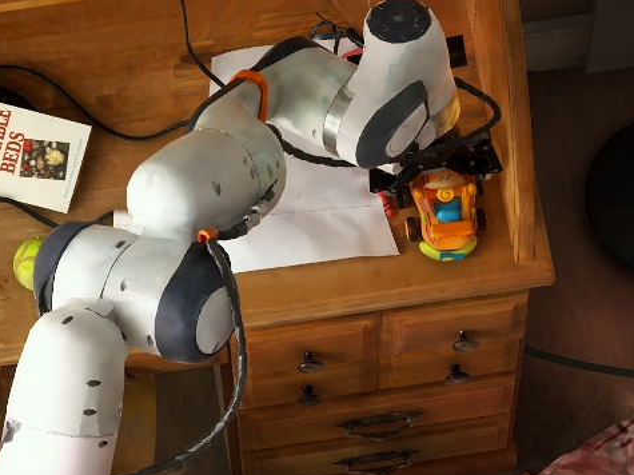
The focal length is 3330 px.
Is the white paperback book at pixel (51, 159) more than 2 m from where the picture was taken?
=> yes
Please report the distance between the lens and point (445, 471). Answer in a sentence.
=> Point (445, 471) has a depth from the camera of 4.45 m.
What's the camera depth reading for point (342, 387)? Answer in a sentence.
=> The distance from the camera to point (342, 387) is 4.08 m.
From the camera, how far is point (454, 62)? Answer in a sentence.
=> Measured from the camera, point (454, 62) is 3.71 m away.
Roughly how far is the white paperback book at pixel (51, 159) from point (106, 300) in the actual scene? Answer in a sentence.
=> The segment joining the white paperback book at pixel (51, 159) and point (106, 300) has a length of 0.63 m.
